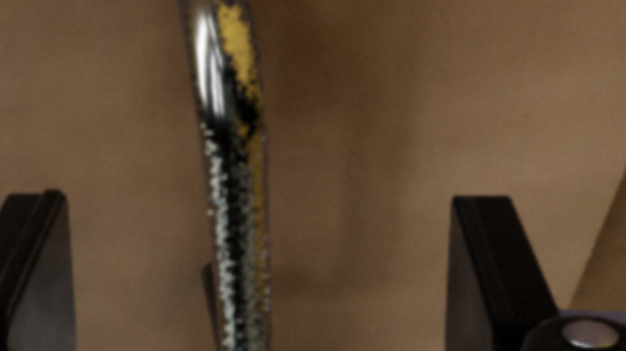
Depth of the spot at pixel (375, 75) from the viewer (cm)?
Looks like 20.0cm.
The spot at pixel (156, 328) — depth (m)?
Around 0.259m.
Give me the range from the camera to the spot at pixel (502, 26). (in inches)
It's about 7.7in away.
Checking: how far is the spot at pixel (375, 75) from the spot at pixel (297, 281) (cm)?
~6.6cm
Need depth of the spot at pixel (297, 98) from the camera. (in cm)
20.1cm.
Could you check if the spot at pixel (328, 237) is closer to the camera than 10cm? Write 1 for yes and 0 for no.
0
